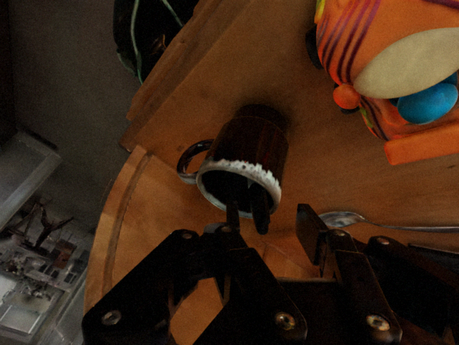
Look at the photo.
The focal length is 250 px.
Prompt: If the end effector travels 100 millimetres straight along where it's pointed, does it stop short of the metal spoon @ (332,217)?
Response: yes

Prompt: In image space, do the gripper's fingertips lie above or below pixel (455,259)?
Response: above

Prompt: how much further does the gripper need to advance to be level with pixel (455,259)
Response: 107 millimetres

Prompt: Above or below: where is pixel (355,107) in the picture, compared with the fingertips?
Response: above

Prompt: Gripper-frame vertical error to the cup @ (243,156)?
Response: 32 millimetres up

